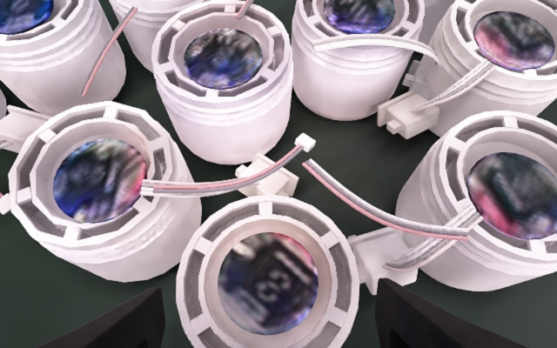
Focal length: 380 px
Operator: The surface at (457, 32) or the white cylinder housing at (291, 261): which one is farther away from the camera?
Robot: The surface at (457, 32).
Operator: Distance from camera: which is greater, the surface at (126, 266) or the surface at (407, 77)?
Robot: The surface at (407, 77).
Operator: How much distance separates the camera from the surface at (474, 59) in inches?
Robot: About 5.5 inches.
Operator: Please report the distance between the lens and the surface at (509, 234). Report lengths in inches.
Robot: About 4.3 inches.
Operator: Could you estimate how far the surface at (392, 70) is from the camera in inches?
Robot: About 6.1 inches.
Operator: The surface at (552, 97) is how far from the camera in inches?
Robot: About 5.7 inches.
